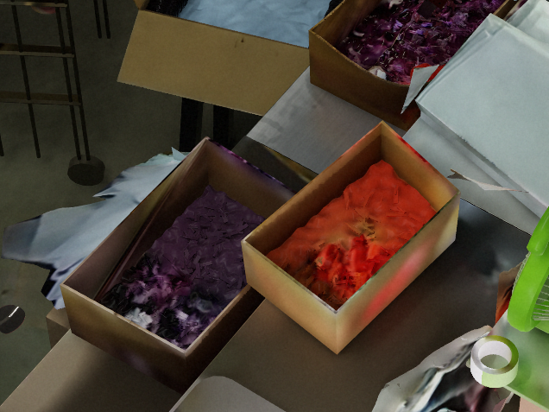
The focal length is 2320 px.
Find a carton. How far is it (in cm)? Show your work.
Pixel: (258, 268)
Endpoints: (278, 308), (428, 162)
Apparent span = sqrt((428 - 278)**2 + (308 - 162)**2) = 209 px
Actual span ~ 33.6 cm
Depth = focal length * actual span / apparent span = 2320 * 33.6 / 209 = 373.0 cm
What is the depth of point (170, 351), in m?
3.663
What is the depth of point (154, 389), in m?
3.766
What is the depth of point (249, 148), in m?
4.079
